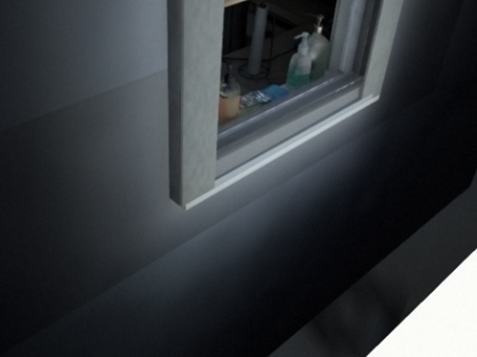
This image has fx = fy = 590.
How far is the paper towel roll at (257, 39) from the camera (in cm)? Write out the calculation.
True size ≈ 28.3 cm
Opposite edges: (252, 74), (263, 3)
Size in pixels = √((263 − 252)² + (74 − 3)²) = 72 px
Depth = focal length × true size ÷ size in pixels = 590 × 28.3 ÷ 72 = 231.9 cm
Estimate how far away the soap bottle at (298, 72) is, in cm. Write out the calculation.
True size ≈ 10.3 cm
Opposite edges: (296, 87), (302, 54)
Size in pixels = √((302 − 296)² + (87 − 54)²) = 34 px
Depth = focal length × true size ÷ size in pixels = 590 × 10.3 ÷ 34 = 178.7 cm
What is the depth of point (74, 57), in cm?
100.5
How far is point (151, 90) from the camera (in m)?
1.176
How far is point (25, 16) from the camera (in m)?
0.903
